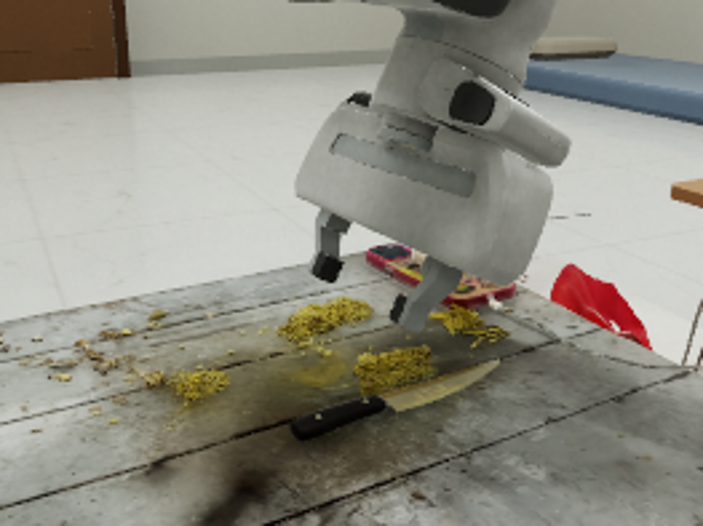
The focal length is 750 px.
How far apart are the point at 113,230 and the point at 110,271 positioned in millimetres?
273

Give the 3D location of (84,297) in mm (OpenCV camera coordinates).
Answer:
(-524, 67, 1457)

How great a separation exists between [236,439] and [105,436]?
0.289 feet

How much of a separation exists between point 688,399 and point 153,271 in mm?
1224

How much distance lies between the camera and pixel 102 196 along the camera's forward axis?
211.5 centimetres

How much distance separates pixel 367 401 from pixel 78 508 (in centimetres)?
19.9

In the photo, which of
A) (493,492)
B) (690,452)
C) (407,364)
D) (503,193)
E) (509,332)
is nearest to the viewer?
(503,193)

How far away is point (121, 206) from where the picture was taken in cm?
202.1

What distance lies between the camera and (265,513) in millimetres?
440

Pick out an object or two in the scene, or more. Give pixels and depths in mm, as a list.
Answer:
- kitchen knife (412, 396): 555 mm

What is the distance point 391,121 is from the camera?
0.476 metres

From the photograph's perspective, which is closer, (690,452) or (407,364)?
(690,452)

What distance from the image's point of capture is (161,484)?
0.462 metres

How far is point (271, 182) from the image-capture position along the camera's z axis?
227.2 cm

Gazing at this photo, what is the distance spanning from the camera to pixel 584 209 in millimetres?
2055

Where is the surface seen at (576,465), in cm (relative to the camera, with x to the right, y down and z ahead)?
(14.0, 12.7, 49.2)

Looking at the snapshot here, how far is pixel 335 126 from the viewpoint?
1.771ft

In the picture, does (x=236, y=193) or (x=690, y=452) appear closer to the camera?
(x=690, y=452)
